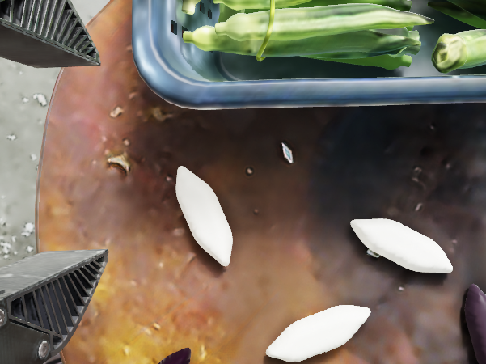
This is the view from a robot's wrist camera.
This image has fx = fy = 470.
L/R of pixel (395, 314) w.r.t. gripper - right
L/R of pixel (386, 97) w.r.t. gripper - right
vertical aim offset for pixel (386, 97), gripper frame - 3.2 cm up
